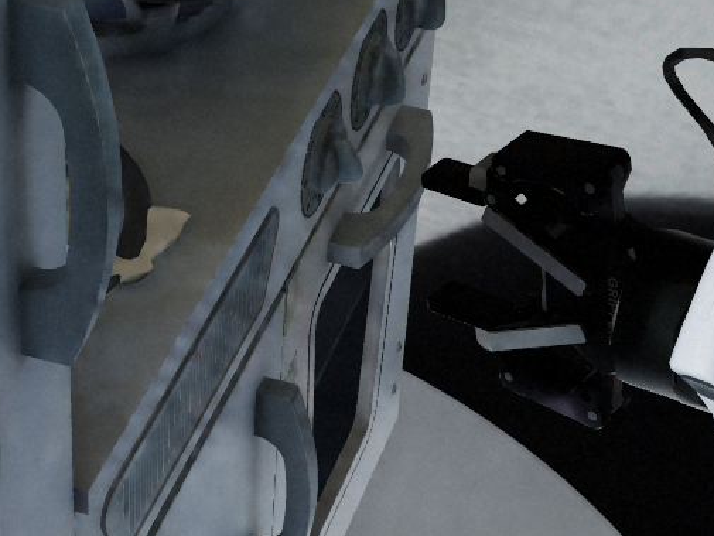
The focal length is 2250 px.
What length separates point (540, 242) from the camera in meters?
1.03

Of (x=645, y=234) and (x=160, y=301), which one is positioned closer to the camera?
(x=160, y=301)

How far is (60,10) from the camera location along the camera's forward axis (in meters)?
0.60

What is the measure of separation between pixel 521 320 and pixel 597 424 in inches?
2.51

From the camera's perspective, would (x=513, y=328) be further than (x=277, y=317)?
Yes

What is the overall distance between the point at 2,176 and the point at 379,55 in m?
0.45

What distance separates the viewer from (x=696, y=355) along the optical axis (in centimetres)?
91.6

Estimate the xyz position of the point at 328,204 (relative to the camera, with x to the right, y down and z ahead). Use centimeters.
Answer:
(-1.3, -3.0, 105.6)

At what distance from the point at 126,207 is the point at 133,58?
0.361 ft

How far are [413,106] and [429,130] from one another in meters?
0.05

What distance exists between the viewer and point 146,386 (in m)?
0.81

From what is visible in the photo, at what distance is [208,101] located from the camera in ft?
3.14

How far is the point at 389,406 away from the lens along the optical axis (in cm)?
134.3

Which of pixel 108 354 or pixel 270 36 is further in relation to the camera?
pixel 270 36

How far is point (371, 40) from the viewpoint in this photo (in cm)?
106.1

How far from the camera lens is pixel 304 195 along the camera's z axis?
39.45 inches

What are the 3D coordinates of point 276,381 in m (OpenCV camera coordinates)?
(-0.036, 0.050, 1.001)

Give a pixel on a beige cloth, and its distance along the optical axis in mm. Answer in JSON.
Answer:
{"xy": [156, 239], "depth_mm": 874}
